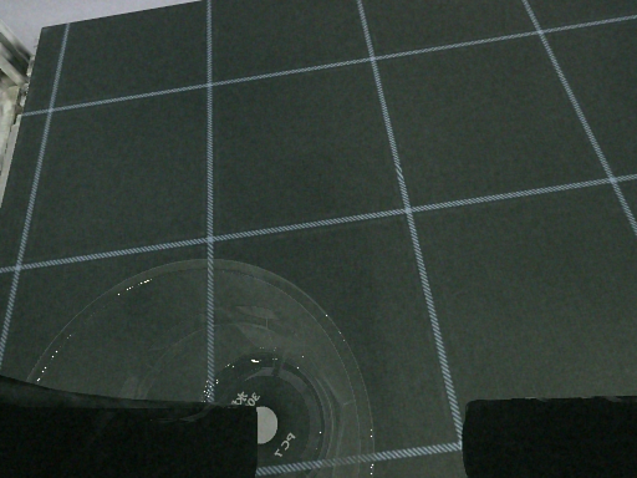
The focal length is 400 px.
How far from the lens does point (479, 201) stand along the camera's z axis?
0.20 meters

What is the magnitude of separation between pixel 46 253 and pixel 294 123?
15.3 cm

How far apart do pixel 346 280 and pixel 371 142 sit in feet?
0.27

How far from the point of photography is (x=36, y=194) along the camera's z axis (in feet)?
0.75

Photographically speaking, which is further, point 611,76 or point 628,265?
point 611,76

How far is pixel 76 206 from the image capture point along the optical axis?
0.22m

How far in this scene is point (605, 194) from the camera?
197 millimetres

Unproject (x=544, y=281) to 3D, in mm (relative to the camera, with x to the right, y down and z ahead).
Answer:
(104, 20, 183)

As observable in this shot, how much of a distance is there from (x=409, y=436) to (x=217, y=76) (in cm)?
22.9

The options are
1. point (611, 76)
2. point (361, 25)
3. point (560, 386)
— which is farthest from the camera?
point (361, 25)

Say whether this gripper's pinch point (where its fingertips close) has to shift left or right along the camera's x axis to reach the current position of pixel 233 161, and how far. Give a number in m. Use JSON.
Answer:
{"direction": "left", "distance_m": 0.057}

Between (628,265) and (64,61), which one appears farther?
(64,61)

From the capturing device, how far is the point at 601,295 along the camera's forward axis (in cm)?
17.8

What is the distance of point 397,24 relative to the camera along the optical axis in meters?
0.26

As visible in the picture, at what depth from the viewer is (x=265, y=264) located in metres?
0.20

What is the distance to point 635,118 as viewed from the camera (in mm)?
213

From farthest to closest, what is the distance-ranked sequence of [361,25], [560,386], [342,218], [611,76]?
1. [361,25]
2. [611,76]
3. [342,218]
4. [560,386]

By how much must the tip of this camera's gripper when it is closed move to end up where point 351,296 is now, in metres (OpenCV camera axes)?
(0.008, -0.001, 0.114)

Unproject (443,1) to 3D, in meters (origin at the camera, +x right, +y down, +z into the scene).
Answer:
(0.083, -0.157, 0.261)

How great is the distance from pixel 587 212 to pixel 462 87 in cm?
9.7

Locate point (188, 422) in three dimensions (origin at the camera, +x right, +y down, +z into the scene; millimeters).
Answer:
(-12, 16, 35)

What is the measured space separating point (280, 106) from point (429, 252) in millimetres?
124

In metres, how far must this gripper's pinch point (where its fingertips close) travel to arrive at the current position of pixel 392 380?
0.10

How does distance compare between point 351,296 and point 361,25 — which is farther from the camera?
point 361,25

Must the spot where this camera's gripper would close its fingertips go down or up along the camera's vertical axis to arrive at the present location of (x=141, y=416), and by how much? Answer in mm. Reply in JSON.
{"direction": "up", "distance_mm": 16}

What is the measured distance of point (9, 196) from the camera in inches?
9.00

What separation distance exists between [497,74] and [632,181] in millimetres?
93
